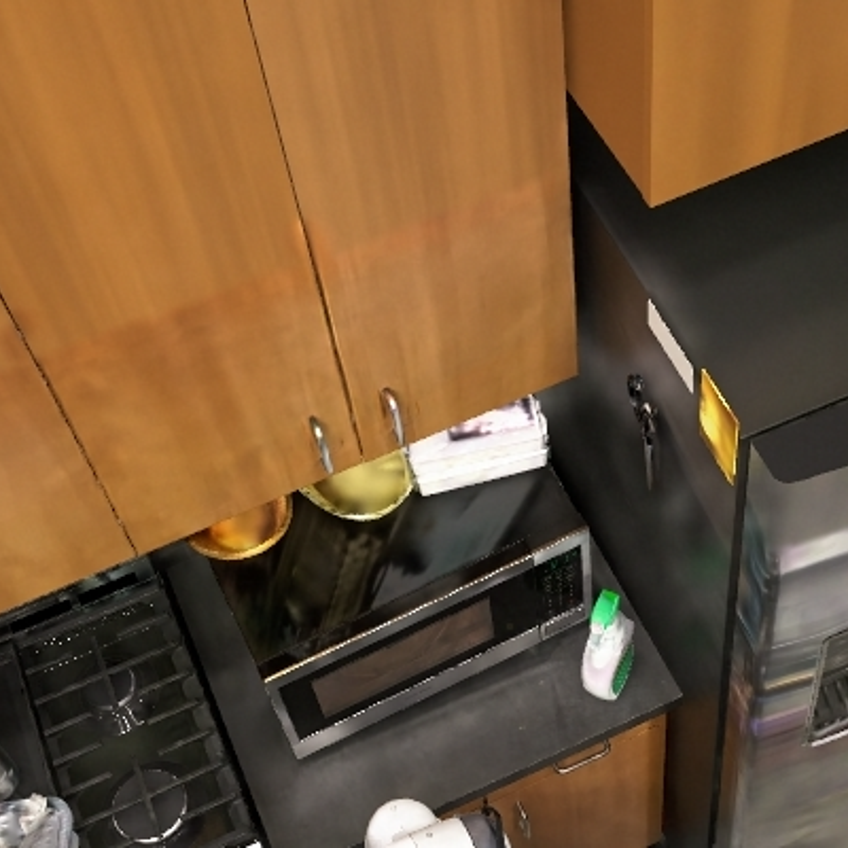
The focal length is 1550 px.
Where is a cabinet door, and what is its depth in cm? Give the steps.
Position in the image: (418, 274)
Edge pixels: (303, 232), (568, 163)
Apparent size = sqrt((568 - 303)^2 + (232 - 163)^2) = 274 px
Real size ≈ 34.8 cm
Depth = focal length * real size / apparent size = 1550 * 34.8 / 274 = 196.9 cm
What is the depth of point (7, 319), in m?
1.726
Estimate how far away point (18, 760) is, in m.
2.455
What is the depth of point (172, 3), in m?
1.503
